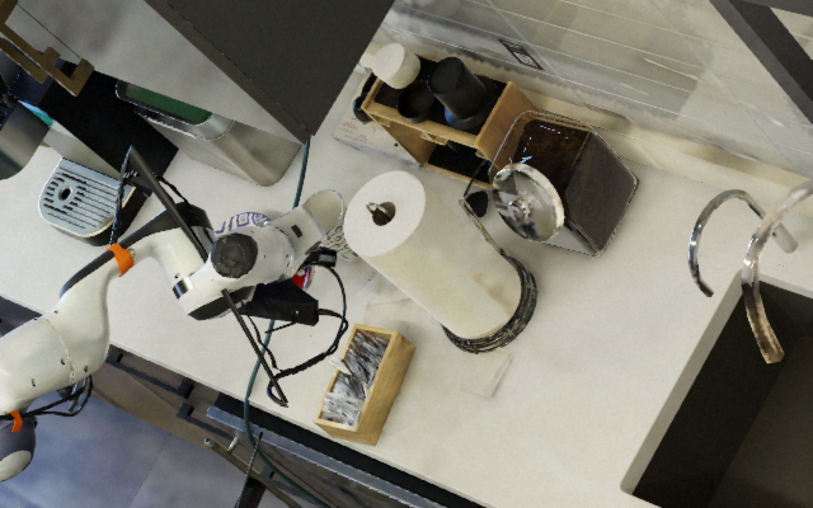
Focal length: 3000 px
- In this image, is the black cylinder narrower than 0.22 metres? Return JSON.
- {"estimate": true}
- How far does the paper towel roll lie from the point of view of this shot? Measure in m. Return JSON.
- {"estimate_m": 4.50}
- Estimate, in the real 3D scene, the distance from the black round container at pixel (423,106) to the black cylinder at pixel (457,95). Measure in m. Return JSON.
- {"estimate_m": 0.13}
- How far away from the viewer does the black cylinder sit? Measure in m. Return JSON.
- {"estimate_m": 4.57}
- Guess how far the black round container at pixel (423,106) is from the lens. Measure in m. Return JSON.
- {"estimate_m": 4.69}
